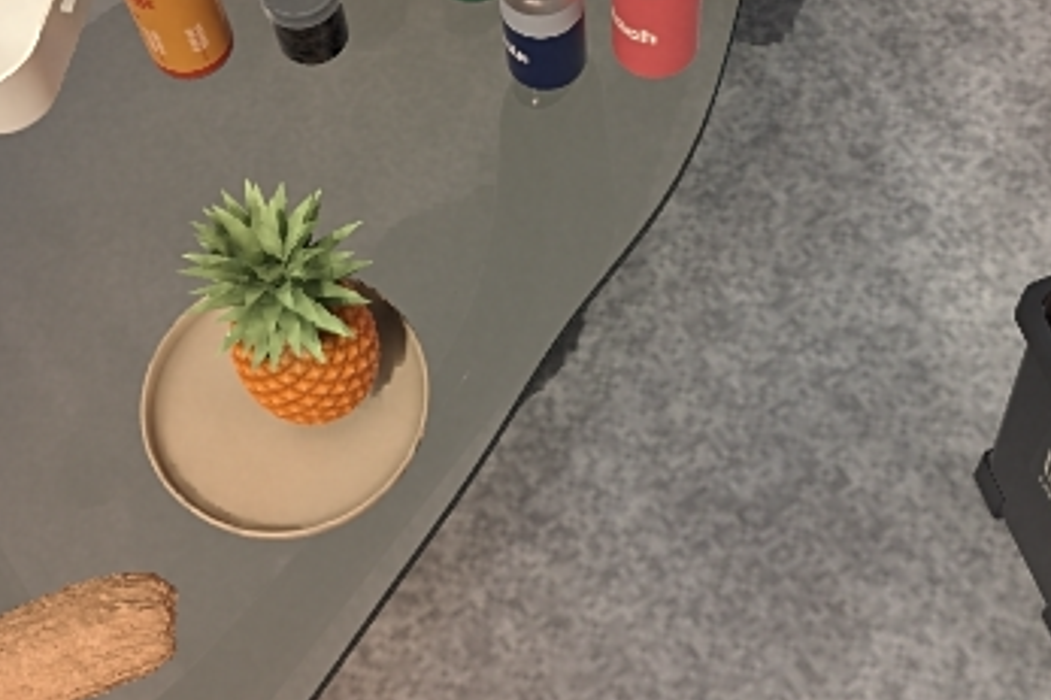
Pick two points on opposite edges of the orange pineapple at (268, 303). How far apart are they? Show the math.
Real size ≈ 10.6 cm
Opposite edges: (187, 311), (359, 295)
Size in the image = √((359 - 187)² + (311 - 295)²) = 173 px
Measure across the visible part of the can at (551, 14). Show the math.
Real size ≈ 5.7 cm
Opposite edges: (503, 17), (584, 13)
Size in the image = √((584 - 503)² + (17 - 13)²) = 81 px
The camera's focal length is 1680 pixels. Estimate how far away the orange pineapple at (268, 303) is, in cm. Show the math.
Distance from the camera = focal length × real size / size in the image = 1680 × 10.6 / 173 = 102.9 cm
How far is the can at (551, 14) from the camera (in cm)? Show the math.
Distance from the camera = focal length × real size / size in the image = 1680 × 5.7 / 81 = 118.2 cm
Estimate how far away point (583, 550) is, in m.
1.51
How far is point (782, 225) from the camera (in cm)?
162.9
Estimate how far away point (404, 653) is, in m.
1.49
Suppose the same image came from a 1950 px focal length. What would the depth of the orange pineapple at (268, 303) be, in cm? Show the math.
Distance from the camera = focal length × real size / size in the image = 1950 × 10.6 / 173 = 119.5 cm
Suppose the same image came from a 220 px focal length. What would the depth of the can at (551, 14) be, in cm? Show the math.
Distance from the camera = focal length × real size / size in the image = 220 × 5.7 / 81 = 15.5 cm
